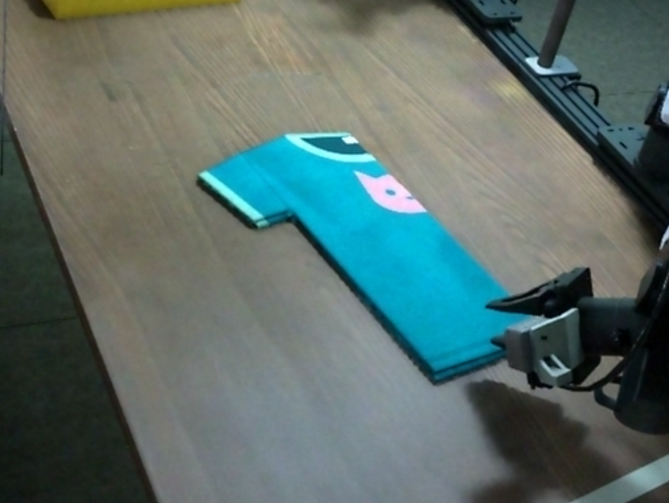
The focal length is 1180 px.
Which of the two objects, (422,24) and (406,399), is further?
(422,24)

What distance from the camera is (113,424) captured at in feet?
6.753

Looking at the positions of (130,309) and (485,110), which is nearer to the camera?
(130,309)

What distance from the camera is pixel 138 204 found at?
52.78 inches

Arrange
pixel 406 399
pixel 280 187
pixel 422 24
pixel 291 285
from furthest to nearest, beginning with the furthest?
pixel 422 24 → pixel 280 187 → pixel 291 285 → pixel 406 399

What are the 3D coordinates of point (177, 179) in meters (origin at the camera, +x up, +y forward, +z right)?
(0.085, 1.393, -0.185)

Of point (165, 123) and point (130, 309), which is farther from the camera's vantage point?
point (165, 123)

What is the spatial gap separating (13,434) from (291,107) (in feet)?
2.692

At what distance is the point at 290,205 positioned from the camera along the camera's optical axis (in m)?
1.378

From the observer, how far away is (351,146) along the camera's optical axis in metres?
1.503

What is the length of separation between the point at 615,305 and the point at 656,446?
0.173 m

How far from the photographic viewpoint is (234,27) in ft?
5.609

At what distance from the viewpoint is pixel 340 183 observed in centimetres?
143.4

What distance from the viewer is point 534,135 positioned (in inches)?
64.23

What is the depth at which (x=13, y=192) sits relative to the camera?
2510mm

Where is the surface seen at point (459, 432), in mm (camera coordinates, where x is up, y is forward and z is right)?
(-176, 1156, 122)

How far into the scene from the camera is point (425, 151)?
5.070ft

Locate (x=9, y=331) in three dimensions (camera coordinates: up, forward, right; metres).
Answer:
(-0.148, 2.186, -0.602)

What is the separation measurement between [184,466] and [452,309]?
0.373 meters

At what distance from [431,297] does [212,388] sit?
0.940 ft

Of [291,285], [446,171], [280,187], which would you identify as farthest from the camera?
[446,171]

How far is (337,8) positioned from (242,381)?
0.837 meters

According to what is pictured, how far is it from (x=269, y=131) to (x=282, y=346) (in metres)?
0.397
